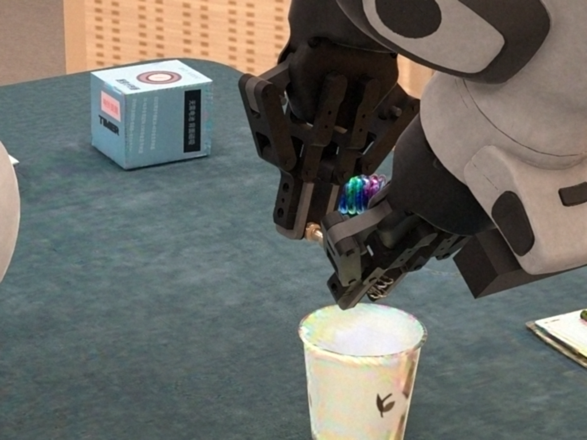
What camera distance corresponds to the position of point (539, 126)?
0.906m

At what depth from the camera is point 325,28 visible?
1.080 meters

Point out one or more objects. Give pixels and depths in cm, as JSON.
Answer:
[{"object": "light blue box", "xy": [157, 131], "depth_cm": 161.3}]

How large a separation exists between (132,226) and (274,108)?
16.92 inches

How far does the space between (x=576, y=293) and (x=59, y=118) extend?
0.579m

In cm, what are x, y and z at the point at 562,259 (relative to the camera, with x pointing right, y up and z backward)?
(13.5, -2.0, -92.3)

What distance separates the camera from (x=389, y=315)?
45.05 inches

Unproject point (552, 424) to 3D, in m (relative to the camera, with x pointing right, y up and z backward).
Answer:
(0.168, -0.132, -1.193)

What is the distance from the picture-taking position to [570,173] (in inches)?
36.84

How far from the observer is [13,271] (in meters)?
1.401

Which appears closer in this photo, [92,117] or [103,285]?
[103,285]

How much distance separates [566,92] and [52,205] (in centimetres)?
73.2

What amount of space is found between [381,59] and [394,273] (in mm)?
134

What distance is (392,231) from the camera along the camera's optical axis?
100.9 cm

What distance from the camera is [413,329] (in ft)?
3.709

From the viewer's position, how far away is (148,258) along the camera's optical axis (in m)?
1.432

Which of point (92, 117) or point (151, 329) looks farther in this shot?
point (92, 117)

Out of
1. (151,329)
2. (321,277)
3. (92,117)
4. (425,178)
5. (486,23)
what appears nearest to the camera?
(486,23)
